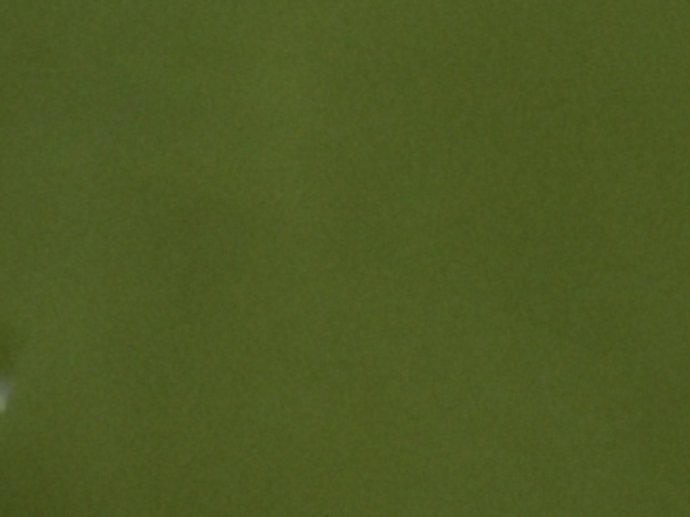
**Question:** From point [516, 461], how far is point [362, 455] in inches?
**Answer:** 1.5

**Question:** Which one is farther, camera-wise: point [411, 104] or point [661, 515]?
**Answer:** point [411, 104]

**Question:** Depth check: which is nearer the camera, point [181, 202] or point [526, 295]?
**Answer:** point [526, 295]

